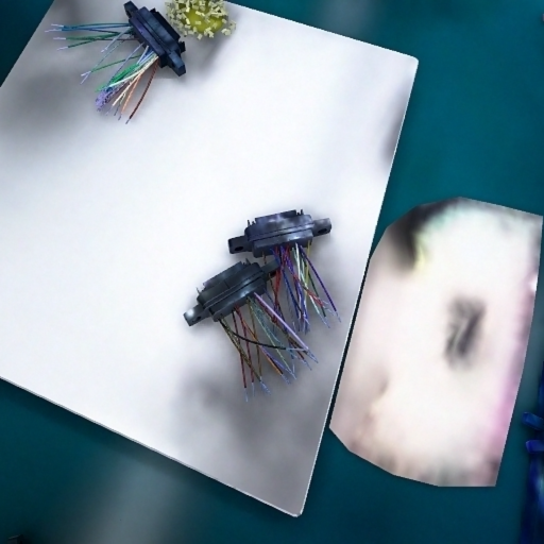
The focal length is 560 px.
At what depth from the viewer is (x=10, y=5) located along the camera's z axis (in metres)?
0.614

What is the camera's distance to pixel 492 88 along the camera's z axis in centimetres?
62.7

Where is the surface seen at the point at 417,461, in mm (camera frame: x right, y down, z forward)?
(128, 167, 494)

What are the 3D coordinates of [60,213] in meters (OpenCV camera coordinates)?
(-0.190, -0.053, 0.504)

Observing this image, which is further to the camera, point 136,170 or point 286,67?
point 286,67

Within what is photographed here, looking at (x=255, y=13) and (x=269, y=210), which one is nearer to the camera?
(x=269, y=210)

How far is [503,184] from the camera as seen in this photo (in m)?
0.590

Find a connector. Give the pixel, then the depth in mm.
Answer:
(145, 27), 545 mm

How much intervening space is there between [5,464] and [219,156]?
0.328 metres

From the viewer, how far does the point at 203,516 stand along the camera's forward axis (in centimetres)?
47.1

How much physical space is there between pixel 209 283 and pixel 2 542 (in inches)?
10.53

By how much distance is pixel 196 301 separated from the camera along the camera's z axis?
0.488 m

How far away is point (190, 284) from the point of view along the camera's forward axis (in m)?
0.493

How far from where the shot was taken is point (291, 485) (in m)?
0.448

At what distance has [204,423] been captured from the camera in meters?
0.457

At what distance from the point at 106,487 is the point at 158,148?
30.6 centimetres

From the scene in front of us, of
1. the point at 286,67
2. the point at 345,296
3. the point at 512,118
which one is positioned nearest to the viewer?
the point at 345,296

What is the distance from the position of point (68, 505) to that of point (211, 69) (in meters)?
0.423
